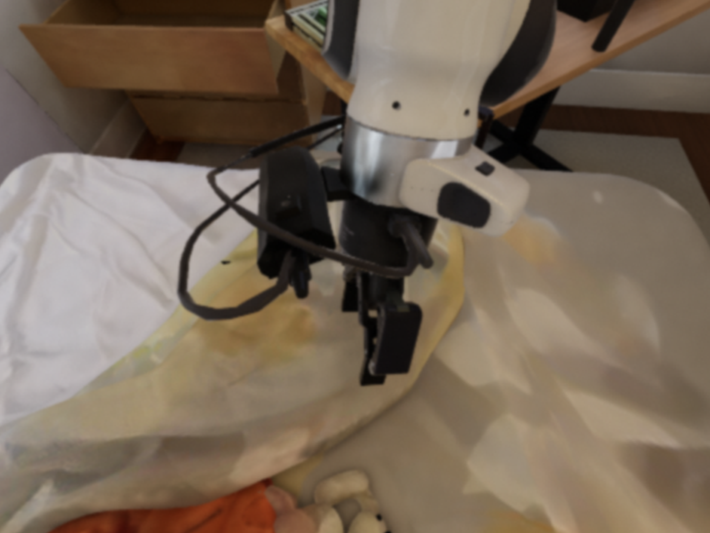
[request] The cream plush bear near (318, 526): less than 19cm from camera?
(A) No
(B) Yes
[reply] A
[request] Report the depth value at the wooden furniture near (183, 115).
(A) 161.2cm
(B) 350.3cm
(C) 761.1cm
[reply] A
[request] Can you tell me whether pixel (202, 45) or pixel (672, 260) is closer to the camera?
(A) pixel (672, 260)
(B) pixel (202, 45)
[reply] A
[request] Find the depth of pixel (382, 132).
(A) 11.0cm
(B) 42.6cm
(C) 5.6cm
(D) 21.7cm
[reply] D
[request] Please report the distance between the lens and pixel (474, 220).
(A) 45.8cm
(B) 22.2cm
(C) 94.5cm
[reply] B
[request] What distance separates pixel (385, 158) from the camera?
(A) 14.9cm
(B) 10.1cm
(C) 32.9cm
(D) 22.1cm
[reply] D
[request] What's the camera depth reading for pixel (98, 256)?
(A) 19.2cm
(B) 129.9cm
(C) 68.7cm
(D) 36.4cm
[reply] C
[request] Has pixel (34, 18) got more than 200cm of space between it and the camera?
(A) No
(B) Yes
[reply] A
